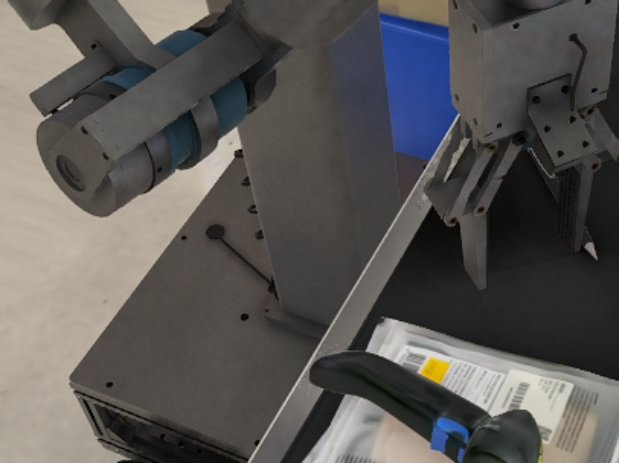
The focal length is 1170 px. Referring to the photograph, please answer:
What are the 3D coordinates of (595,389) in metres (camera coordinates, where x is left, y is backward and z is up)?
(-0.187, -0.755, -0.103)

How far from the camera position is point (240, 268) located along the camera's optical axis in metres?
1.686

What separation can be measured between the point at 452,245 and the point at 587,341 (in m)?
0.135

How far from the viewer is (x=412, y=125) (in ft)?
6.341

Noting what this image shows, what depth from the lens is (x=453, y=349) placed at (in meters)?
0.797

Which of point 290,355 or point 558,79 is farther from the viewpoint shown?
point 290,355

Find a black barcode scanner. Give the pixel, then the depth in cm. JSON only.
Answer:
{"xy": [487, 454], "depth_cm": 64.5}

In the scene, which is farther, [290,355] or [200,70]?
[290,355]

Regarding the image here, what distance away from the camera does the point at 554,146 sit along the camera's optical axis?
24.93 inches

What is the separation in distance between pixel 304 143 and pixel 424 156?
69.2cm

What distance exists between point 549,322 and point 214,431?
753mm

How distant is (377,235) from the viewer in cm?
148.3

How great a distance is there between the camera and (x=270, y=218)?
57.41 inches

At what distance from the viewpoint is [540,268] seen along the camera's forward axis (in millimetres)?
879

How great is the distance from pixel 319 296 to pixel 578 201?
825 mm

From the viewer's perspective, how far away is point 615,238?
0.889m

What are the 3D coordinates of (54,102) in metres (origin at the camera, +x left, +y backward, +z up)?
(0.145, -0.672, 0.073)

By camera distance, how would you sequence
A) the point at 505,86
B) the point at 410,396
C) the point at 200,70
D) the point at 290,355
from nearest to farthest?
the point at 505,86 → the point at 200,70 → the point at 410,396 → the point at 290,355
